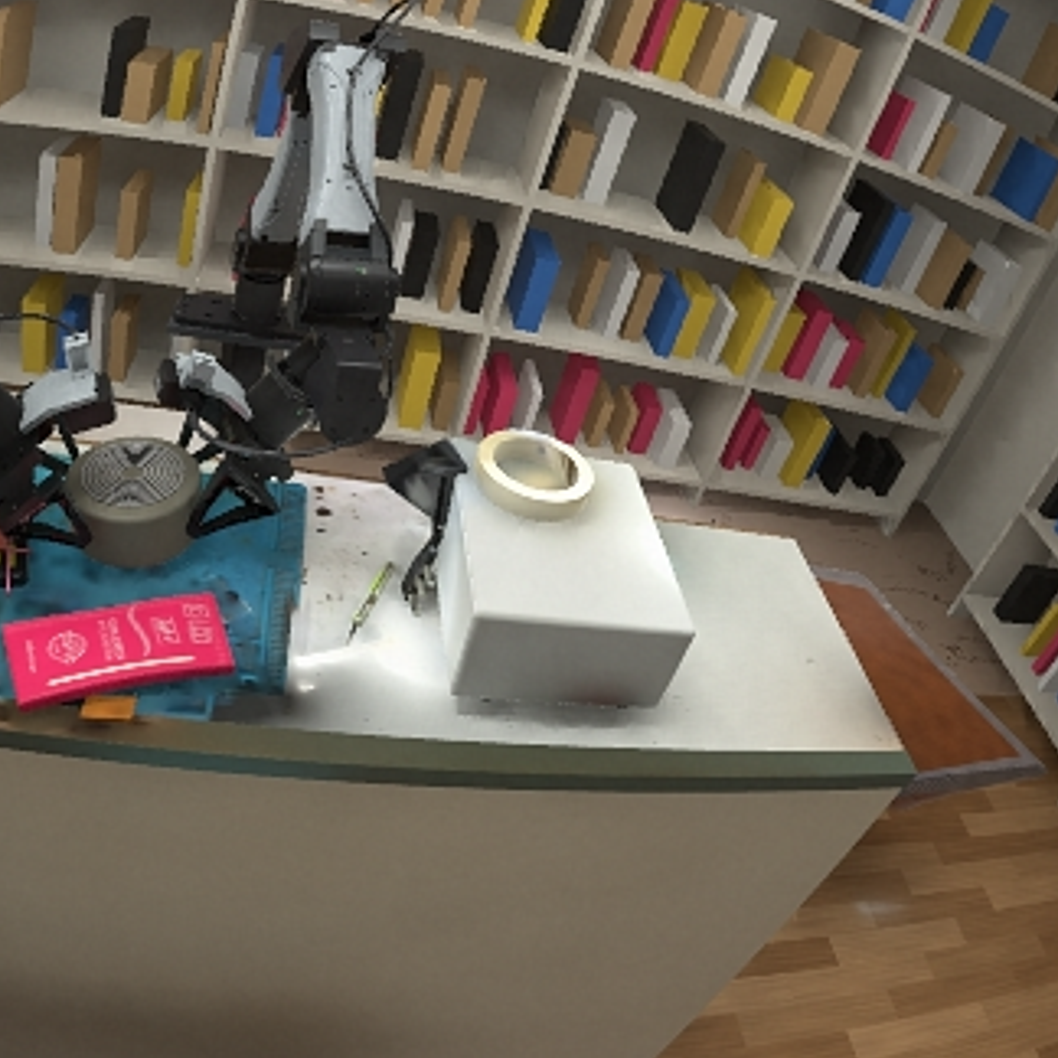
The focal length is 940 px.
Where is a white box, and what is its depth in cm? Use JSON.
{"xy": [504, 573], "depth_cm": 71.2}
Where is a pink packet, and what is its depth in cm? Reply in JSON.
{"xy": [142, 654], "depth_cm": 62.6}
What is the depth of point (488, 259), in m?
2.075
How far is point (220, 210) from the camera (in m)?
1.977
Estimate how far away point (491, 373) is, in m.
2.379
